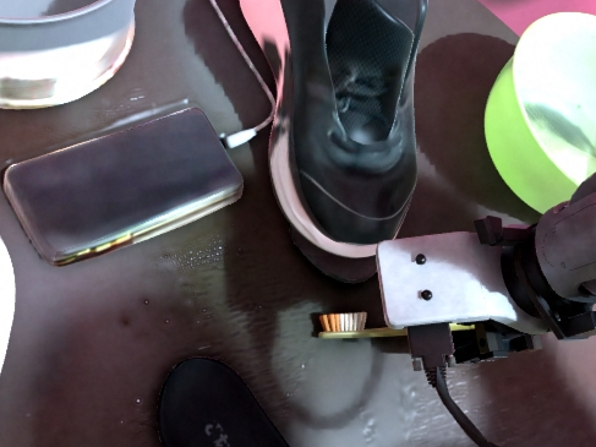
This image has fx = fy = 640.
How much distance separates the camera from the yellow toothbrush located at (355, 322)? Tell me briefly. Depth: 442 millimeters.
Tell me the distance between the spot at pixel (136, 173) and the spot at pixel (450, 383). Tell me briefly. 269 millimeters
Check: the spot at pixel (450, 383) nearer than 710 millimeters to camera? Reply YES or NO. YES.
